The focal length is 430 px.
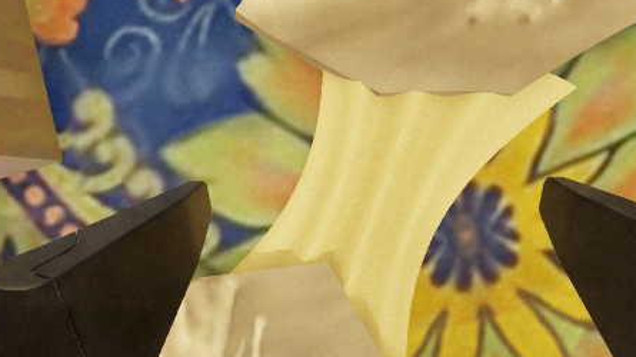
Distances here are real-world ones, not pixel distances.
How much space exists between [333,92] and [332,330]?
0.16m

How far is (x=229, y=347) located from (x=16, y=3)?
0.859ft

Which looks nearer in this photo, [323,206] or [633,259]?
[633,259]

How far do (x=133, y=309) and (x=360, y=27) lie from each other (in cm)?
23.5

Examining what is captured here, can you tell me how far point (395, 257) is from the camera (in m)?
0.28

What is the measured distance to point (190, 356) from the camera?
26.3 cm

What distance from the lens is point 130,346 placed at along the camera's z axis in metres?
0.08

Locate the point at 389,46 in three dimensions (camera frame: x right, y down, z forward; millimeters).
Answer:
(47, -84, 268)

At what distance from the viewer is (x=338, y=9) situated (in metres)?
0.28

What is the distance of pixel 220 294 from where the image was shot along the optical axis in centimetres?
27.1

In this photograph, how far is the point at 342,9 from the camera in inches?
10.82

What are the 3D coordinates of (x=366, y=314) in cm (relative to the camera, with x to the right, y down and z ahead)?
(3.4, 9.1, 28.4)

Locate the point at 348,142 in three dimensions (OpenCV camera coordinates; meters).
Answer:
(0.021, -0.024, 0.278)

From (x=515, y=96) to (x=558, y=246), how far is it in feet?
0.70

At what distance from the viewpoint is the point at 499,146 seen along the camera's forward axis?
0.28 m

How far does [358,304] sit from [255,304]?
0.218 feet

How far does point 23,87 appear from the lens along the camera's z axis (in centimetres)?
28.0

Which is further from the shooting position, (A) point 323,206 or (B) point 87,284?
(A) point 323,206

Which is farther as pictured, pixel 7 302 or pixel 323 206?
pixel 323 206

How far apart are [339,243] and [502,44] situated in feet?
0.54

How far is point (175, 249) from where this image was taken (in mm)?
94
